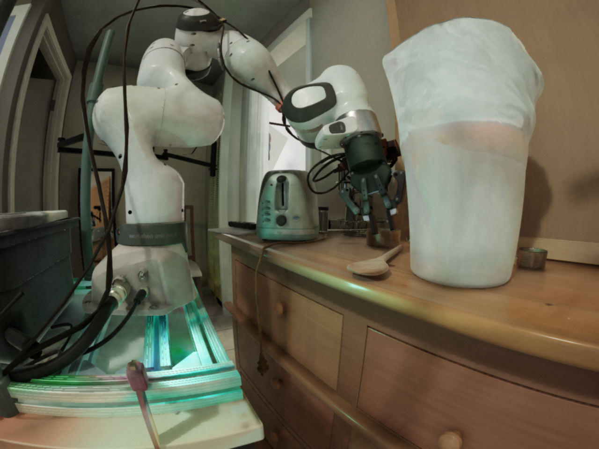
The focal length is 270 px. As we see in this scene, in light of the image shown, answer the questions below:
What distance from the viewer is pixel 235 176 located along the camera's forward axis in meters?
2.129

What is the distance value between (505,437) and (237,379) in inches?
13.28

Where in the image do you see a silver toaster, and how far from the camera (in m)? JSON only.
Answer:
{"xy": [290, 199], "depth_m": 0.645}

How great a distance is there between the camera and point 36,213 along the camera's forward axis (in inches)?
10.29

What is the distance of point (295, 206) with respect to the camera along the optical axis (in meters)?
0.644

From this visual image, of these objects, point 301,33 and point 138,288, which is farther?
point 301,33

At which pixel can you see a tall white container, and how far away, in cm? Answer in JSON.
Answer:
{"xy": [443, 189], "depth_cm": 27.7}

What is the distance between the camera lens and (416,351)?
30.9 centimetres

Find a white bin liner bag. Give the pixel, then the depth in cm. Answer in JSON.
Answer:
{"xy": [469, 76], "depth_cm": 23.4}

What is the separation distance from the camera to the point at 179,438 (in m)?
0.185

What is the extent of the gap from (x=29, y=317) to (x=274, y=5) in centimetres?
190.5

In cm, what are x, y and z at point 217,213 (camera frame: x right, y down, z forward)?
(-69.9, -9.4, 220.7)

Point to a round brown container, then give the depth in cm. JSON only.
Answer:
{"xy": [394, 241], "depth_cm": 58.7}

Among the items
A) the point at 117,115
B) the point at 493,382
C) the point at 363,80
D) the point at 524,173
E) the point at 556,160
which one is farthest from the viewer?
the point at 363,80

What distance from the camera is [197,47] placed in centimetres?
53.6

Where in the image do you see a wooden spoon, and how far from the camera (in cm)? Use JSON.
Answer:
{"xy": [379, 266], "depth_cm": 35.7}

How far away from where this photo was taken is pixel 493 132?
9.22 inches

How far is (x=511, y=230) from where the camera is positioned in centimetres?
24.9

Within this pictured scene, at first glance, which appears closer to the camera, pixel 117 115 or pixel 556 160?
pixel 117 115

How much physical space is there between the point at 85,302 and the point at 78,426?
0.236 meters

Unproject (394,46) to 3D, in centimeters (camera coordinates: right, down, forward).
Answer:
(31.9, -59.9, 71.9)

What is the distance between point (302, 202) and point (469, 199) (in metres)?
0.434
